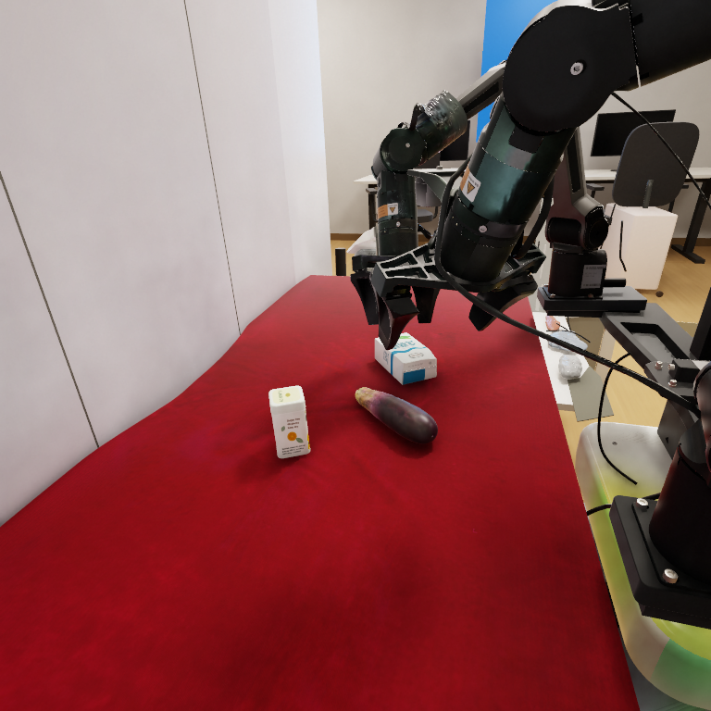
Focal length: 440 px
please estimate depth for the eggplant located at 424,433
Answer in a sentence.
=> The eggplant located at 424,433 has a depth from the camera of 54.5 centimetres.
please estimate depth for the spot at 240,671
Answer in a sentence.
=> The spot at 240,671 has a depth from the camera of 33.4 centimetres.
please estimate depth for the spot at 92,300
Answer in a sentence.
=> The spot at 92,300 has a depth from the camera of 57.2 centimetres.
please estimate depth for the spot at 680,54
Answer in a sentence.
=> The spot at 680,54 has a depth from the camera of 21.7 centimetres.
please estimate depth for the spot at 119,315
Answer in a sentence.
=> The spot at 119,315 has a depth from the camera of 62.0 centimetres.
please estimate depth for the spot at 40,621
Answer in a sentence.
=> The spot at 40,621 has a depth from the camera of 37.6 centimetres.
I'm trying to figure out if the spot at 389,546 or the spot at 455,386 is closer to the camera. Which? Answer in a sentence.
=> In this photo, of the spot at 389,546 and the spot at 455,386, the one closer to the camera is the spot at 389,546.
